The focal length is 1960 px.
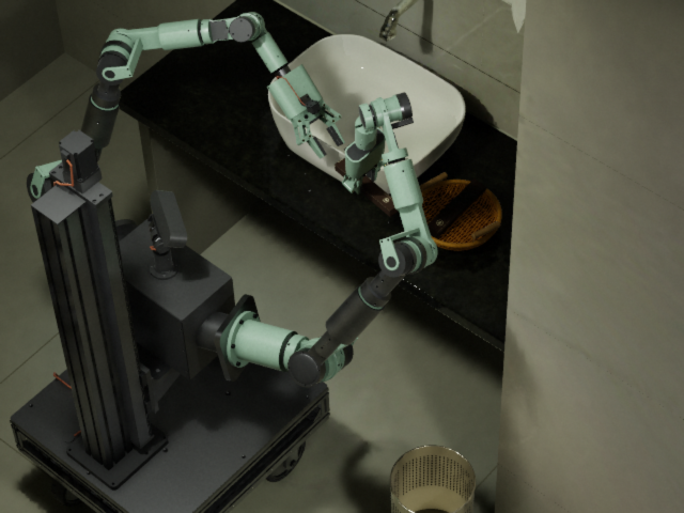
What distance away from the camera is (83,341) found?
4.263 meters

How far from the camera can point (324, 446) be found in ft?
16.851

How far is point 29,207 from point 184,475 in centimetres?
134.6

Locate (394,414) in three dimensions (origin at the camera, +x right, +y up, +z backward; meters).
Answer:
(0.140, -0.418, -5.196)

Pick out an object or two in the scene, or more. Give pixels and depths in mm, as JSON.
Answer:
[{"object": "metallic tap", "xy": [385, 31], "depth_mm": 4588}, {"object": "dark brown box", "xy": [457, 211], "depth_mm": 4584}]

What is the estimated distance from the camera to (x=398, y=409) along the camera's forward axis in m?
5.205

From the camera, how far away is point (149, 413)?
15.015 ft

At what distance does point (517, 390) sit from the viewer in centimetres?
443.0

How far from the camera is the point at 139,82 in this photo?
16.192 feet

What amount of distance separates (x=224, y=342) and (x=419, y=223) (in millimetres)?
553

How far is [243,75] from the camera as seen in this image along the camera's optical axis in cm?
494.3

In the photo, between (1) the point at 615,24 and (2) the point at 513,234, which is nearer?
(1) the point at 615,24

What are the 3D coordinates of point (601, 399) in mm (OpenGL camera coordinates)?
(557, -307, -4213)

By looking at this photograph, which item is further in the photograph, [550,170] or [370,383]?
[370,383]

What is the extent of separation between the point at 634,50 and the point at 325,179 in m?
1.405

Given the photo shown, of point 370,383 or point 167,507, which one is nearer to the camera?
point 167,507

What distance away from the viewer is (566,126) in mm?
3698

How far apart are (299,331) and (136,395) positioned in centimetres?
95.5
